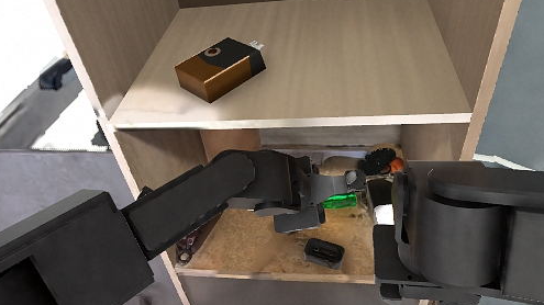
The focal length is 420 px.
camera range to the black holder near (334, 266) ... 24.2 inches
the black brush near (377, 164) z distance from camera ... 29.5 inches
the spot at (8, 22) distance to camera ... 26.7 inches
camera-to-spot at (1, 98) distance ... 31.2 inches
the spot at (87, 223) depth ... 14.1 inches
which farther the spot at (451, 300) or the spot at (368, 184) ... the spot at (368, 184)
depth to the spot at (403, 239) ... 14.0 inches
